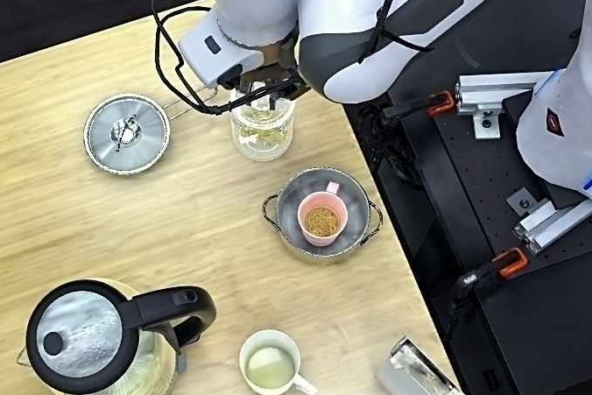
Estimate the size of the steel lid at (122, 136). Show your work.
Actual size ≈ 12.2 cm
Edges: (95, 164), (157, 102)
Size in pixels = sqrt((157 - 95)^2 + (164 - 102)^2) = 88 px
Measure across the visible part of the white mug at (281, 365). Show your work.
Actual size ≈ 7.0 cm
Edges: (247, 382), (300, 357)
Size in pixels = sqrt((300 - 247)^2 + (382 - 357)^2) = 59 px
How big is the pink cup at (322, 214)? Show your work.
Actual size ≈ 6.7 cm
Edges: (315, 192), (331, 242)
Size in pixels = sqrt((331 - 315)^2 + (242 - 192)^2) = 52 px
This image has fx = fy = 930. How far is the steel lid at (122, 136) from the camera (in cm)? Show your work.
Distance = focal length * actual size / size in pixels = 930 * 12.2 / 88 = 128.9 cm
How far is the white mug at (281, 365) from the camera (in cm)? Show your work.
Distance = focal length * actual size / size in pixels = 930 * 7.0 / 59 = 110.3 cm
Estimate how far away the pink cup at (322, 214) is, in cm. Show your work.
Distance = focal length * actual size / size in pixels = 930 * 6.7 / 52 = 119.8 cm
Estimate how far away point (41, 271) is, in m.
1.25
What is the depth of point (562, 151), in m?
1.19
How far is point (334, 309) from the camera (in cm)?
120.4
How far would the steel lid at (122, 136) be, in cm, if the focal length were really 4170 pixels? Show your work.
Distance = focal length * actual size / size in pixels = 4170 * 12.2 / 88 = 578.1 cm
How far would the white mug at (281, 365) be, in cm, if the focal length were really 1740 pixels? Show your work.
Distance = focal length * actual size / size in pixels = 1740 * 7.0 / 59 = 206.4 cm
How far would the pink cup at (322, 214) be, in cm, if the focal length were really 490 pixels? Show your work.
Distance = focal length * actual size / size in pixels = 490 * 6.7 / 52 = 63.1 cm
